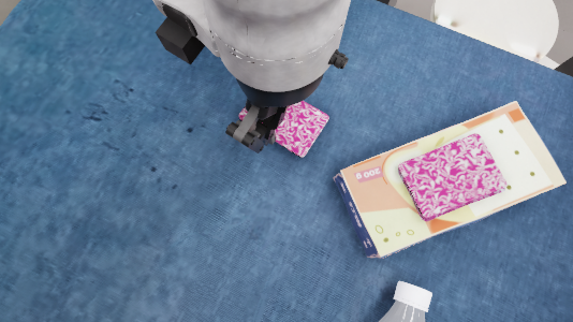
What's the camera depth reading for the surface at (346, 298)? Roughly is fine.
The surface at (346, 298) sits about 41cm away.
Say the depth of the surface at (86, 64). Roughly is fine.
Around 48cm.
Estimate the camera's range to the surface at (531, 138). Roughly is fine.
The camera is 40cm from the surface at (531, 138).
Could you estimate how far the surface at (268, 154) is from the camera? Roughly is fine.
I'd estimate 45cm.
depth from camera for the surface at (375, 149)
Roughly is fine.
The surface at (375, 149) sits about 45cm away.
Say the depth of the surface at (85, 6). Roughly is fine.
Around 49cm.
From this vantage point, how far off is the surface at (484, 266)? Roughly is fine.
Close to 42cm.
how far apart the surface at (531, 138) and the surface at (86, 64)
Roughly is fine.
52cm
